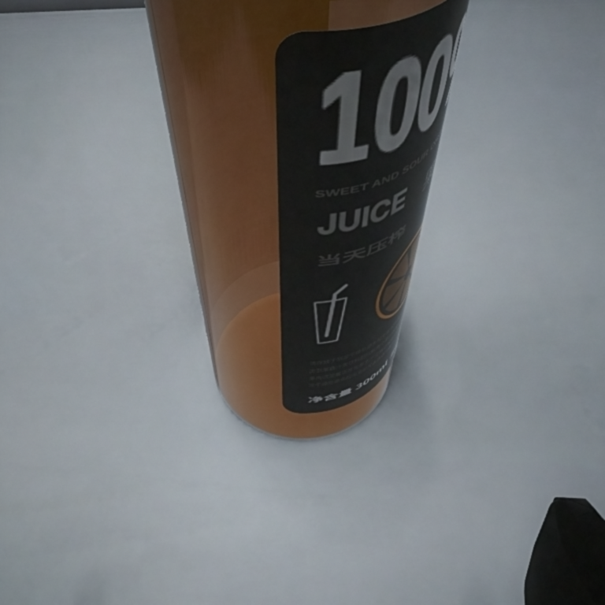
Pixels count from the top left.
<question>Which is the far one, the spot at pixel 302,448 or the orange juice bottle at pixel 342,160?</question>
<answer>the spot at pixel 302,448</answer>
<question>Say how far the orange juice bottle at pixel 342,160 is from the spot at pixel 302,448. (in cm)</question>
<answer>approx. 10.0 centimeters</answer>
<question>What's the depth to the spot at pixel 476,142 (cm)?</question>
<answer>approx. 26.4 centimeters</answer>
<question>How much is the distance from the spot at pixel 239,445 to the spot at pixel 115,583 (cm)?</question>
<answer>approx. 4.6 centimeters</answer>
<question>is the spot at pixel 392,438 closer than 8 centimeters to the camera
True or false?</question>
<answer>false</answer>
